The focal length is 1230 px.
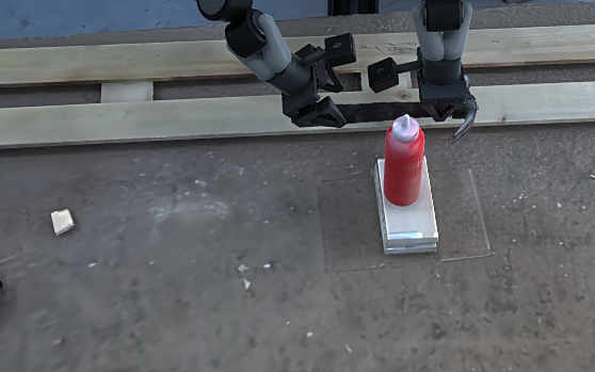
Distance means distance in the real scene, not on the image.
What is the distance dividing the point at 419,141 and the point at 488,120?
26.7 centimetres

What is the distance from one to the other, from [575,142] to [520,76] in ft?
0.520

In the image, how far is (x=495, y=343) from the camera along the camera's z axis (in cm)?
179.2

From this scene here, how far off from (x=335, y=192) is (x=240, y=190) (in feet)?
0.493

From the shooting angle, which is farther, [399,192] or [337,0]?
[337,0]

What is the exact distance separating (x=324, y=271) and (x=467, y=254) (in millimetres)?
221

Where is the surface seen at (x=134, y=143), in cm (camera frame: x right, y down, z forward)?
(-26.4, -6.9, 201.7)

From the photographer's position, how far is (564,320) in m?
1.812

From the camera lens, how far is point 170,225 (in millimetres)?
1924

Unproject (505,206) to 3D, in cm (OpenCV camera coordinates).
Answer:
(32.7, 3.2, 193.1)

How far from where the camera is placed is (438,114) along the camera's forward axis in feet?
6.283

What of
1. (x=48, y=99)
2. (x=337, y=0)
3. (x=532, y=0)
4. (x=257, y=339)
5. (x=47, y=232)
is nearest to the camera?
(x=257, y=339)

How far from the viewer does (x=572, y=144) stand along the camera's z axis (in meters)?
1.998

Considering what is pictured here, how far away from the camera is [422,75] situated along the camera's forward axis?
1.847m

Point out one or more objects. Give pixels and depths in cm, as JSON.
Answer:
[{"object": "red squeeze bottle", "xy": [407, 191], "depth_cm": 184.3}, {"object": "light pine board", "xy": [87, 117], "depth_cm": 201.6}]

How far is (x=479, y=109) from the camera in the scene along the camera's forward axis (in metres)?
2.010

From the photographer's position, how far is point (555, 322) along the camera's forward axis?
181.1cm

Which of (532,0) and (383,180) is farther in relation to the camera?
(532,0)
